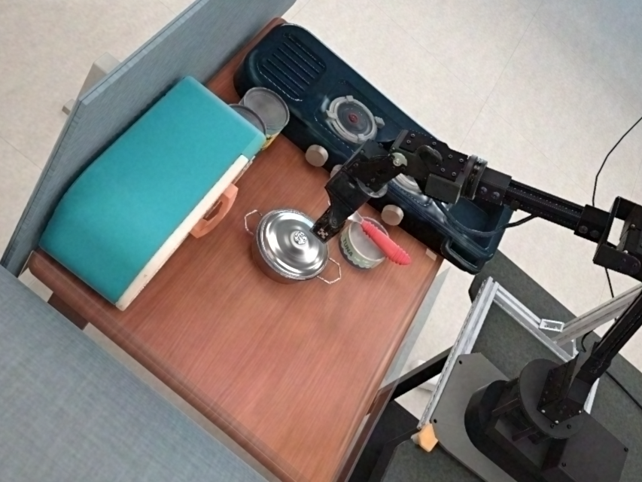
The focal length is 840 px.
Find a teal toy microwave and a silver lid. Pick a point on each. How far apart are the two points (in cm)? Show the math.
Teal toy microwave: at (97, 239), depth: about 80.1 cm
Silver lid: at (296, 248), depth: about 101.1 cm
Gap in the image plane: about 17.6 cm
Depth gap = 101.1 - 80.1 = 21.0 cm
Total distance = sqrt(gap in the image plane^2 + depth gap^2) = sqrt(17.6^2 + 21.0^2) = 27.4 cm
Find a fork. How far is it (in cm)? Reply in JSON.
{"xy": [403, 258], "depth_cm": 109.8}
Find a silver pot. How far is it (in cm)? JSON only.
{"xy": [257, 245], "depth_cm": 101.3}
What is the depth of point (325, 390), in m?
0.99
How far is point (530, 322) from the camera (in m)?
1.27
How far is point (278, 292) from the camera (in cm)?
102.5
